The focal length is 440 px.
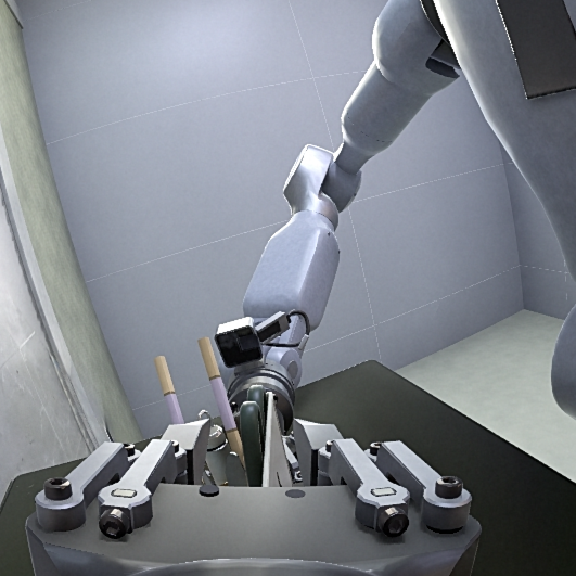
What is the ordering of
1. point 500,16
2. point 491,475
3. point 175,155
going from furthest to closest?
point 175,155 → point 491,475 → point 500,16

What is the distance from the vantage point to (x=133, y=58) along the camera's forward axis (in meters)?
1.58

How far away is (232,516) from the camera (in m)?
0.08

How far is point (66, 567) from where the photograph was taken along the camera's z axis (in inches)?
2.28

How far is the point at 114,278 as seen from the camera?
1.70 m

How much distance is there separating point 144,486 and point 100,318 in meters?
1.79

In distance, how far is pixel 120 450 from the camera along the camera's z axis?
10.3 cm

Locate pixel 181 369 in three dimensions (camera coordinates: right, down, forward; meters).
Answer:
(-0.460, 0.355, 1.849)

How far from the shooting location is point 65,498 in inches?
2.73

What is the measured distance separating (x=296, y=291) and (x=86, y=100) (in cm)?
151.6

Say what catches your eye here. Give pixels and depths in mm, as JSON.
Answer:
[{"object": "wooden chopstick", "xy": [228, 412], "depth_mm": 283}]

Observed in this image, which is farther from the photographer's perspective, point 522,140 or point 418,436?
point 418,436

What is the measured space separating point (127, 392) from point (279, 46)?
168.1cm

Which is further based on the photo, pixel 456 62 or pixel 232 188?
pixel 232 188

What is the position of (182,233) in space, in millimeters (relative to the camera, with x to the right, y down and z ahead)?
(-433, -225, 1767)

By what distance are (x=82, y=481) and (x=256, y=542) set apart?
0.04m

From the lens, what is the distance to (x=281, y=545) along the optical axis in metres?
0.07

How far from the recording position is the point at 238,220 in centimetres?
183.1
